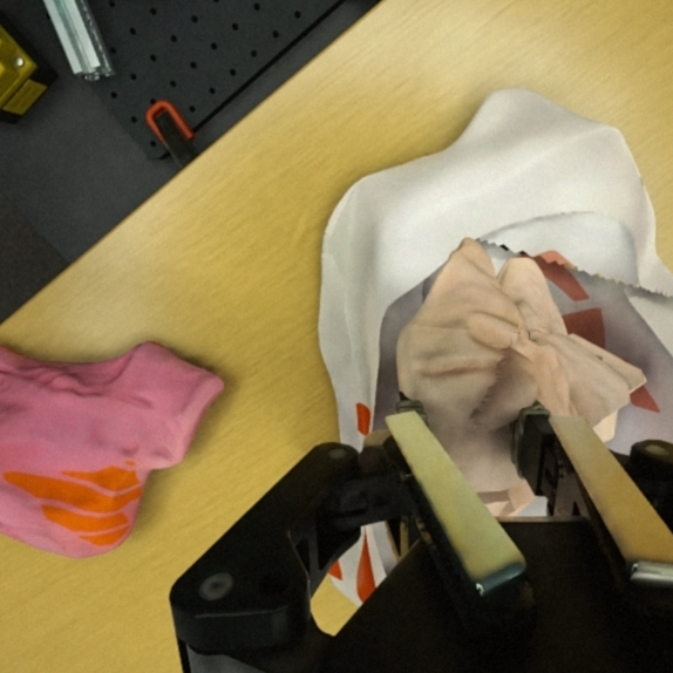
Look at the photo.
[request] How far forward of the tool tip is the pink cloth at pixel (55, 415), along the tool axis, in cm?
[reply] 12.2 centimetres
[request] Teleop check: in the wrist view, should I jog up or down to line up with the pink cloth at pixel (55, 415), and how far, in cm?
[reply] down: 5.9 centimetres
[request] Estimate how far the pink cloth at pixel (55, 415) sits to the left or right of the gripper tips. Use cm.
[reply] left: 25.9 centimetres
